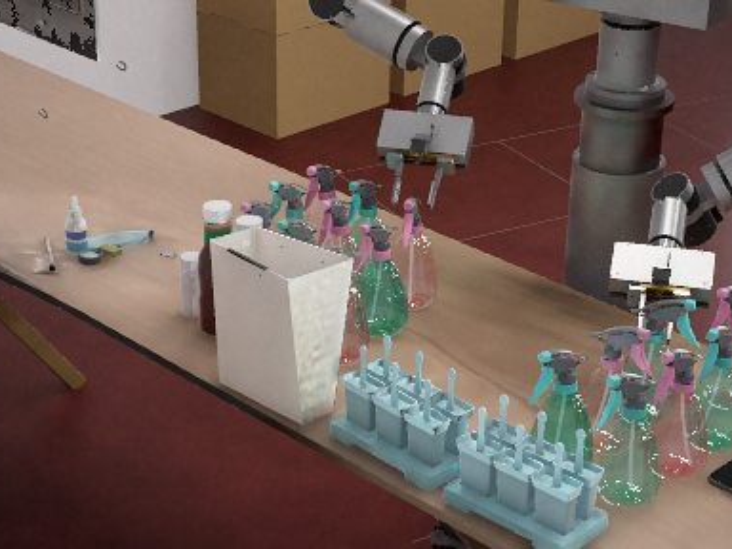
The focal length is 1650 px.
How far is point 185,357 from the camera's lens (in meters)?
2.53

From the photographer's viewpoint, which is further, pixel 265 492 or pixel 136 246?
pixel 265 492

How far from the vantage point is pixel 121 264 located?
2822mm

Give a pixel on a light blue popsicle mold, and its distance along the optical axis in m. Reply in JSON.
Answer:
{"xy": [414, 473], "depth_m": 2.216}

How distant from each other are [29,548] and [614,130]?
148.7 cm

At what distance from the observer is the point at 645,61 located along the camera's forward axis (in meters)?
2.69

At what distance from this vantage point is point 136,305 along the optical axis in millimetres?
2683

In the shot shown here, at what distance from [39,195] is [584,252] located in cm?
101.8

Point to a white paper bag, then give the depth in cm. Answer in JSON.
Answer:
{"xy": [281, 359], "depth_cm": 233.2}

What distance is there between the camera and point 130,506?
3.49 metres

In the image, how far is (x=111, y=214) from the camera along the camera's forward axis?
3007mm

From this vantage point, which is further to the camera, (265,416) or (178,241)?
(178,241)

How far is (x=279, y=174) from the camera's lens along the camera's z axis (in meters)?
3.19

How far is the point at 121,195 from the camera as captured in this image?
3.08m

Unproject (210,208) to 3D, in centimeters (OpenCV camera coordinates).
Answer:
(-23.6, -10.0, 251.4)

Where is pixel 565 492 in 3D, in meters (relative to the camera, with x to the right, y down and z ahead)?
(0.249, 0.273, 2.063)

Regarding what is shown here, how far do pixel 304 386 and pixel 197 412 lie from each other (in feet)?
5.06

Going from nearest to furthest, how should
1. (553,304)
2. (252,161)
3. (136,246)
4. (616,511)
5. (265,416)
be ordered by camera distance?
(616,511)
(265,416)
(553,304)
(136,246)
(252,161)

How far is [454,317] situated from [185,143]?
2.935 feet
